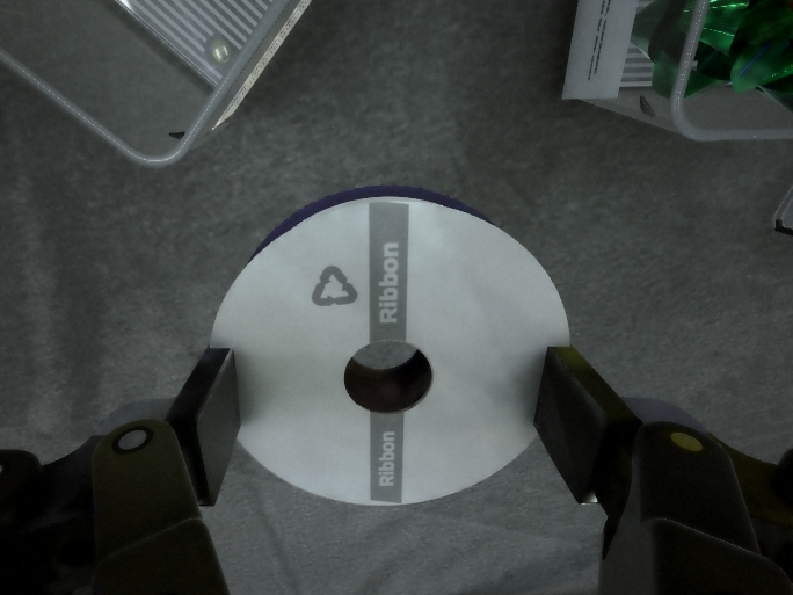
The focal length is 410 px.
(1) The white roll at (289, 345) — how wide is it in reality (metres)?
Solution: 0.08
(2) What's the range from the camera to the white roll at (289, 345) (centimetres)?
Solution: 9
